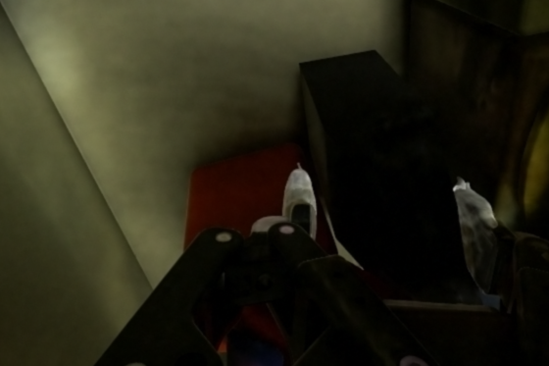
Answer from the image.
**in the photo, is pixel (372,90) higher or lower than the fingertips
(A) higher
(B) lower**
(A) higher

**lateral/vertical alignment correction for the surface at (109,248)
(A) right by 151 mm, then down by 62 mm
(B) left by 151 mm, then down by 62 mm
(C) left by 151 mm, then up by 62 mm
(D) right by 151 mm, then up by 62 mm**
(B) left by 151 mm, then down by 62 mm

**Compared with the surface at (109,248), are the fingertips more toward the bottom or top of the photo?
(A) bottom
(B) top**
(B) top

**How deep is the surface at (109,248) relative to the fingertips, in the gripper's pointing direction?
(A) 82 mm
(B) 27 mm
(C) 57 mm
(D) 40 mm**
(D) 40 mm

